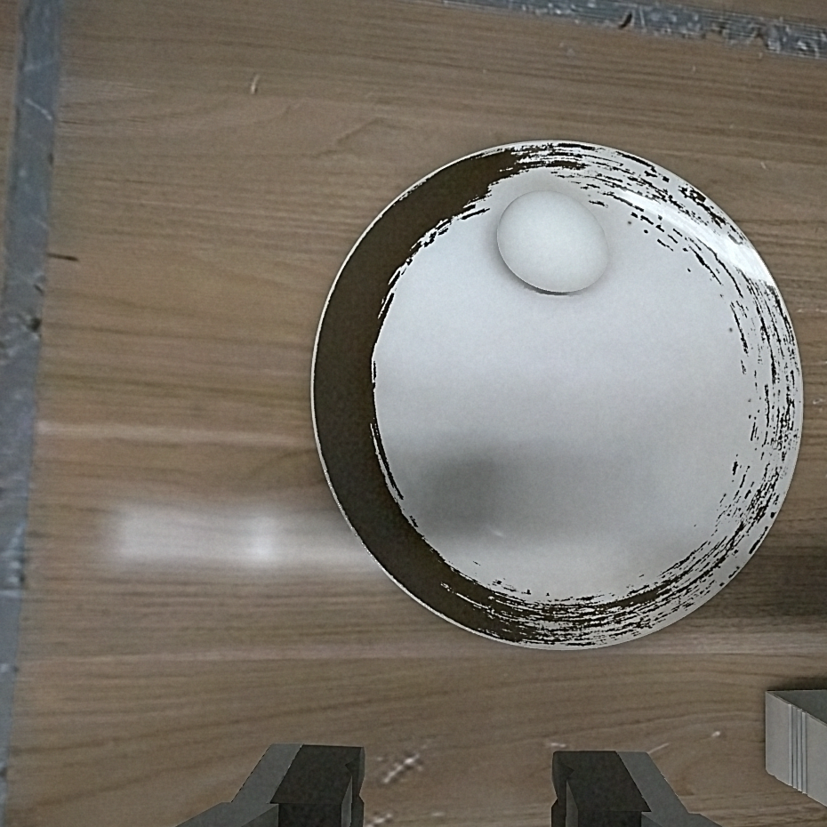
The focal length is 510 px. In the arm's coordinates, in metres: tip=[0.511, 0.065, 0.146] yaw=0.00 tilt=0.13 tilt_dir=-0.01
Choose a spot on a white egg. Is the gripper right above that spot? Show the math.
White egg: at (539, 233)
Going straight down, the gripper lands at: (411, 576)
Gap right in the image ≈ 0.052 m
Gap up in the image ≈ 0.161 m
Image right, in the arm's axes = (cos(yaw), sin(yaw)) = (cos(0.00), sin(0.00)) = (1.000, 0.000)
Image up, in the arm's axes = (-sin(yaw), cos(yaw)) = (0.000, 1.000)
Move = gap right × image right + gap up × image up = 0.052 × (1.000, 0.000) + 0.161 × (0.000, 1.000) = (0.052, 0.161) m
Target = tip + move = (0.511, 0.065) + (0.052, 0.161) = (0.563, 0.226) m
Length of the move = √(0.052² + 0.161²) = 0.169 m
Lined up (within 0.02 m)? 0.169 ≥ 0.02, so no
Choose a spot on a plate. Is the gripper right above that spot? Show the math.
Plate: at (597, 501)
Going straight down, the gripper lands at: (411, 576)
Gap right in the image ≈ 0.099 m
Gap up in the image ≈ 0.037 m
Image right, in the arm's axes = (cos(yaw), sin(yaw)) = (cos(0.00), sin(0.00)) = (1.000, 0.000)
Image up, in the arm's axes = (-sin(yaw), cos(yaw)) = (0.000, 1.000)
Move = gap right × image right + gap up × image up = 0.099 × (1.000, 0.000) + 0.037 × (0.000, 1.000) = (0.099, 0.037) m
Target = tip + move = (0.511, 0.065) + (0.099, 0.037) = (0.610, 0.102) m
Length of the move = √(0.099² + 0.037²) = 0.106 m
Lined up (within 0.02 m)? 0.106 ≥ 0.02, so no
